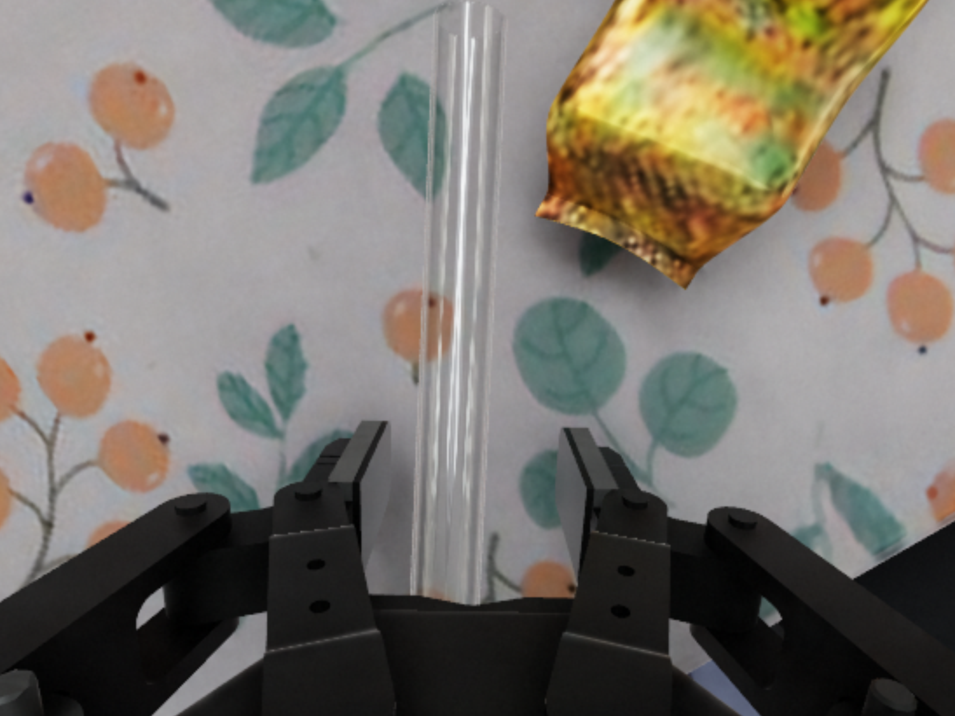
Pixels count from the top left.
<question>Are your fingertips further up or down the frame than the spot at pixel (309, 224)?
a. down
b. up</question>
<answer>a</answer>
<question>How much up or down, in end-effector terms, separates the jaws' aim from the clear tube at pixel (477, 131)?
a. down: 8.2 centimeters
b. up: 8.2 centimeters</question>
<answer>b</answer>
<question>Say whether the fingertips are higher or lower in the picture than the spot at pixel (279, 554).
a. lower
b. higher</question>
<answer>b</answer>
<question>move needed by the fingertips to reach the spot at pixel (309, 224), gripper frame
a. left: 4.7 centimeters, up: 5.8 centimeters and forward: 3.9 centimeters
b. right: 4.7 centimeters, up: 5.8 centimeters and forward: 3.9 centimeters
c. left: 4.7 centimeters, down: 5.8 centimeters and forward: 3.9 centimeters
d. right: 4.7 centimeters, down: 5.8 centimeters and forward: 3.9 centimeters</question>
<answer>a</answer>
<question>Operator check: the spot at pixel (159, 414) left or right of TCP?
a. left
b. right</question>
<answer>a</answer>
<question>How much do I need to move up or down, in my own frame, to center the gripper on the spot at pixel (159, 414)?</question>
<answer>Up: 0.6 centimeters.</answer>
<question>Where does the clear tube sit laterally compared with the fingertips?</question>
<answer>Right: 0.2 centimeters.</answer>
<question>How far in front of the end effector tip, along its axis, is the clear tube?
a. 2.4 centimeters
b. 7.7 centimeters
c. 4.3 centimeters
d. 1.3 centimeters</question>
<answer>a</answer>
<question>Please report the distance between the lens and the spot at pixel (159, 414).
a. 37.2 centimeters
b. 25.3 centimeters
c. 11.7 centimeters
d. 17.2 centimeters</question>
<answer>d</answer>
